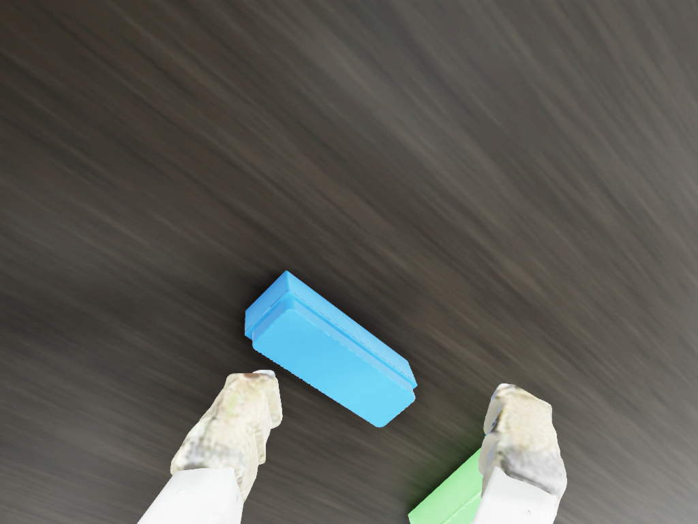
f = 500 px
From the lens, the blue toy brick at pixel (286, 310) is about 13.5 cm away.
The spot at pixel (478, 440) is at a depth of 19.9 cm.
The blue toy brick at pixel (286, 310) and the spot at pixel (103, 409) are 7.6 cm apart.
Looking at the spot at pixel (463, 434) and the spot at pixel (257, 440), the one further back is the spot at pixel (463, 434).
